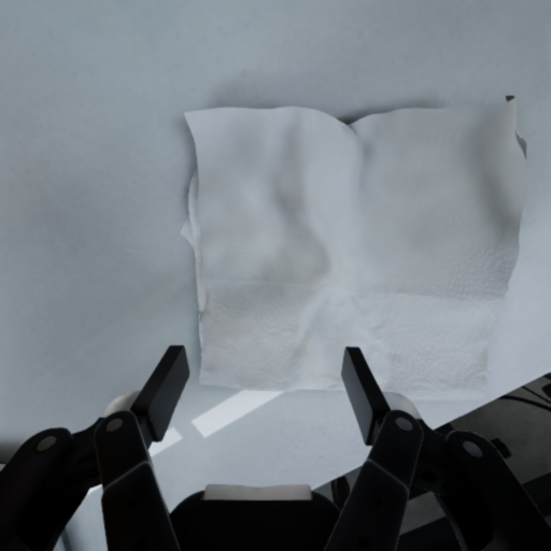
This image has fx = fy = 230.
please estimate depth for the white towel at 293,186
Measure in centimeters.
approx. 14.9 cm

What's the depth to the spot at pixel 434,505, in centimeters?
approx. 125.2 cm

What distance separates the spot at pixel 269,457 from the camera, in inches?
approx. 8.7 in

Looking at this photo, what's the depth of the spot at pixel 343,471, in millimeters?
approx. 220 mm

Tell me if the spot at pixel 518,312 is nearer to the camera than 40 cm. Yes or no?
yes

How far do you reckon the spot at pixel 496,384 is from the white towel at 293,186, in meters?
approx. 0.232 m

